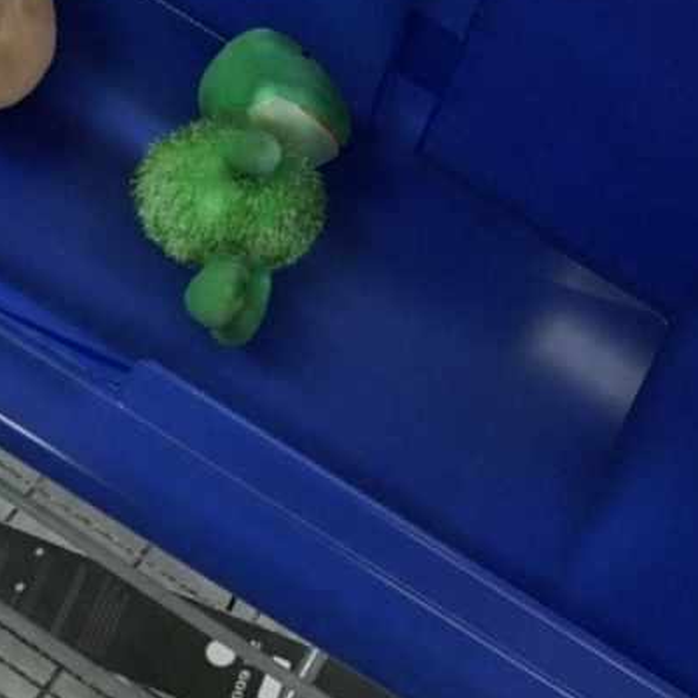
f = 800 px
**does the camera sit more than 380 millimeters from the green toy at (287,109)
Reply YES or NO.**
NO.

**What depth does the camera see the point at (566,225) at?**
Roughly 216 millimeters.

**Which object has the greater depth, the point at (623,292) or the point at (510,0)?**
The point at (623,292).

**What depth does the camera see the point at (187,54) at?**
Roughly 228 millimeters.

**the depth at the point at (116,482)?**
Roughly 73 millimeters.

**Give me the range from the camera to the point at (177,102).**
Roughly 224 millimeters.

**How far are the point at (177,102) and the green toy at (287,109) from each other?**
Roughly 49 millimeters.

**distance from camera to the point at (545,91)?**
Roughly 180 millimeters.

